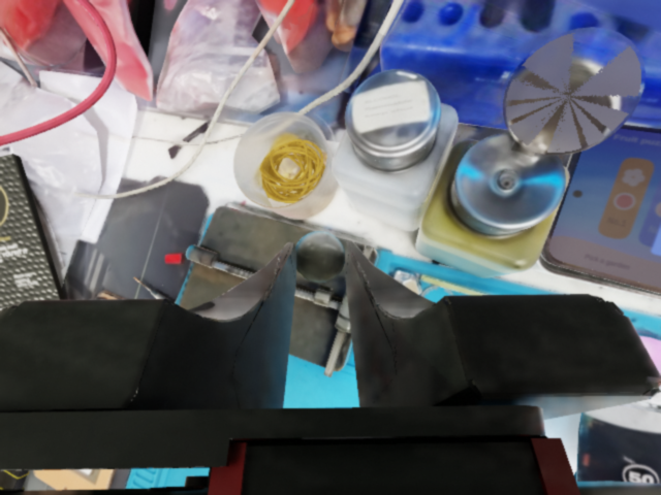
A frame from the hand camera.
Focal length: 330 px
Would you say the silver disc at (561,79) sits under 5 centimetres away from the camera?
No

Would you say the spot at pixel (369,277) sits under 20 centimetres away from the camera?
Yes

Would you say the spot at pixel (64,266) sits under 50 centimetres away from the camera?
Yes

